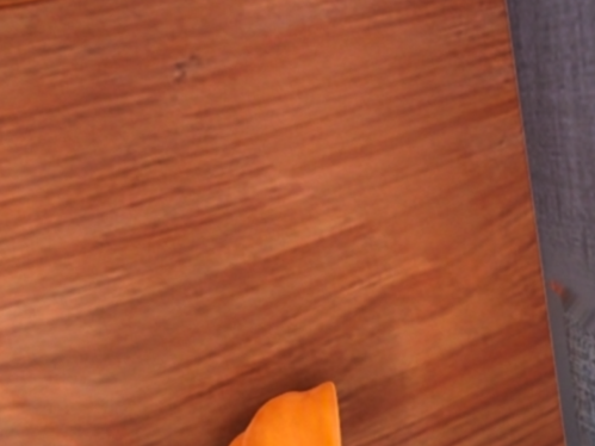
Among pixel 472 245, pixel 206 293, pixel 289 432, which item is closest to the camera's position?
pixel 289 432

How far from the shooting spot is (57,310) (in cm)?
13.2

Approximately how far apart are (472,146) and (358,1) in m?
0.06

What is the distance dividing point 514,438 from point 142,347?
0.435ft

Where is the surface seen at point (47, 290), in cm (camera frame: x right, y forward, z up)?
(-5.8, 13.0, -1.6)

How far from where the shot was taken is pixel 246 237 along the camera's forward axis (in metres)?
0.15

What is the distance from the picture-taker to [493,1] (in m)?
0.16

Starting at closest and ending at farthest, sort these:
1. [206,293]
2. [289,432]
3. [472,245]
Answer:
[289,432]
[206,293]
[472,245]

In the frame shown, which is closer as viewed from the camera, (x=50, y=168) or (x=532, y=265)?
(x=50, y=168)

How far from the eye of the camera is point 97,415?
13.9cm

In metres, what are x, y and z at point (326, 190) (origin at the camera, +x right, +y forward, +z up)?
(0.008, 0.153, 0.009)

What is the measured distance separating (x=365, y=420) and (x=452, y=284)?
0.05 m

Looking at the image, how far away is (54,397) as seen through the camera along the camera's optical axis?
13.4cm

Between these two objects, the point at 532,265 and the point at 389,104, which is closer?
the point at 389,104

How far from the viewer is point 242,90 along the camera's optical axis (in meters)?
0.14

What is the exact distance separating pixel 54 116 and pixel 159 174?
0.03m

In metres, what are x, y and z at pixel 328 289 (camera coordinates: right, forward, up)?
(0.009, 0.158, -0.019)

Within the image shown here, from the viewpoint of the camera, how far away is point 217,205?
142mm

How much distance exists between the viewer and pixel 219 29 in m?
0.14

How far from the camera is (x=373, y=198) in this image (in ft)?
0.52

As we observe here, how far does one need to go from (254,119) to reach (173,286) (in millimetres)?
47

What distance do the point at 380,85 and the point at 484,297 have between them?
0.08 m
